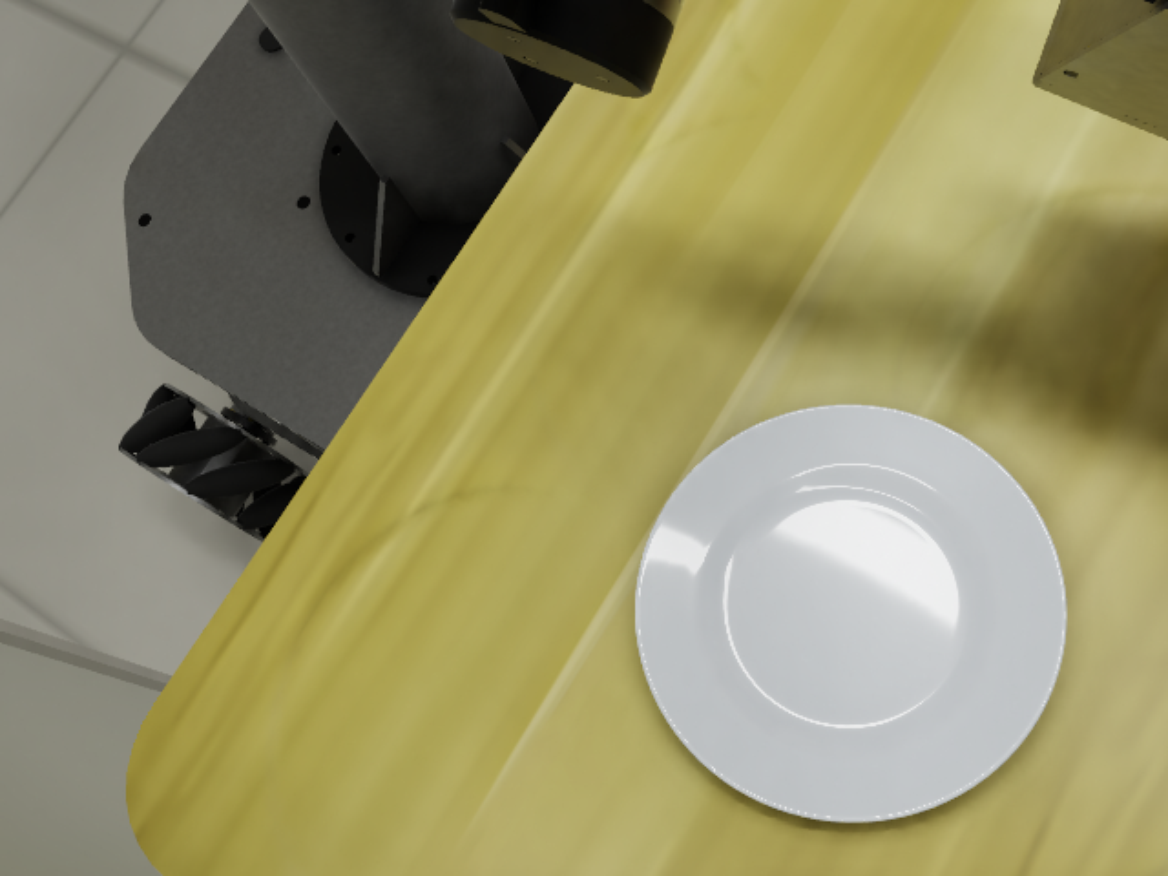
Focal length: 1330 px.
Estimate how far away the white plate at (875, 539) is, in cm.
44.3
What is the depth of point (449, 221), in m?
1.05
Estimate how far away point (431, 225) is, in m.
1.06
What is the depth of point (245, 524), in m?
1.22
